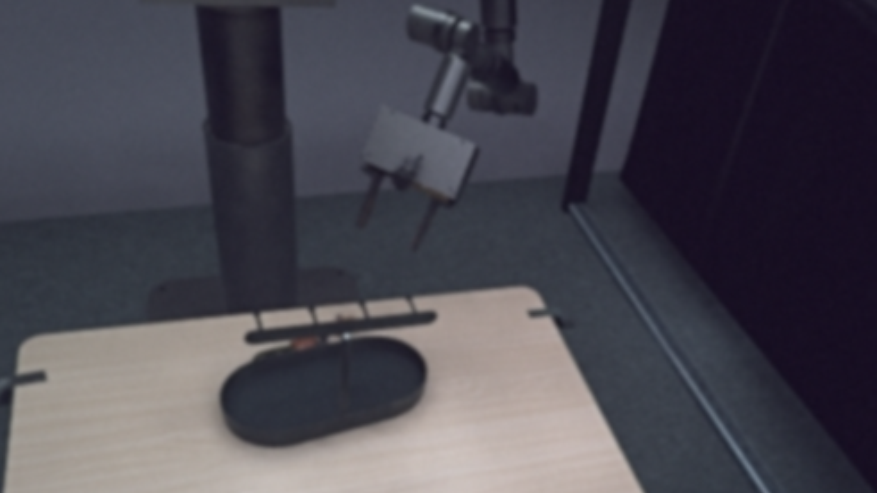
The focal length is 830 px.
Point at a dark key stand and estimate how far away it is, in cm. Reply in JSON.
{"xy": [325, 399], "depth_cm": 121.6}
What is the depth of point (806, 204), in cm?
212.2
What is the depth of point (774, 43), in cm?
215.8
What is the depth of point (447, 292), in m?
2.612
